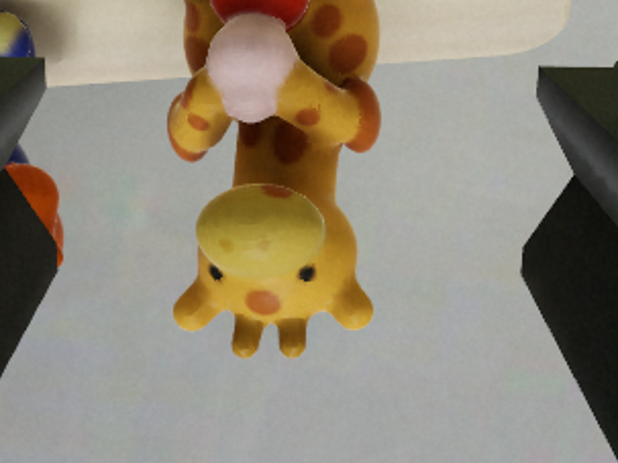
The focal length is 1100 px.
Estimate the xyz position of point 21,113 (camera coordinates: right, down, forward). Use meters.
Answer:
(-0.025, -0.010, 0.095)

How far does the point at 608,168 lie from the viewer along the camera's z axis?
81mm

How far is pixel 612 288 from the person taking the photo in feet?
0.29

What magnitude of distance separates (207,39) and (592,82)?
0.210 feet

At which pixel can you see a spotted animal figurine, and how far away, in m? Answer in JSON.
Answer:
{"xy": [245, 21], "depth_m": 0.135}

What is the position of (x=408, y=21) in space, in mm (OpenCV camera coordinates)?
(15, -32, 168)

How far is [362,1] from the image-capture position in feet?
0.48

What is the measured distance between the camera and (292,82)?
135 mm

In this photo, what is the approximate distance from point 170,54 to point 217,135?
4.1 centimetres

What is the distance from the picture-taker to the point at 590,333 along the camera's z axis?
0.09 meters

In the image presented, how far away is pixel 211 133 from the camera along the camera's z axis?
0.14 m

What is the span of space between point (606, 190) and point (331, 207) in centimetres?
5.7

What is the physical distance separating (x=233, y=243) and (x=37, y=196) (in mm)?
36

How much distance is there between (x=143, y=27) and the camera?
17.0 cm

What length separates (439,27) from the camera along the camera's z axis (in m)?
0.17
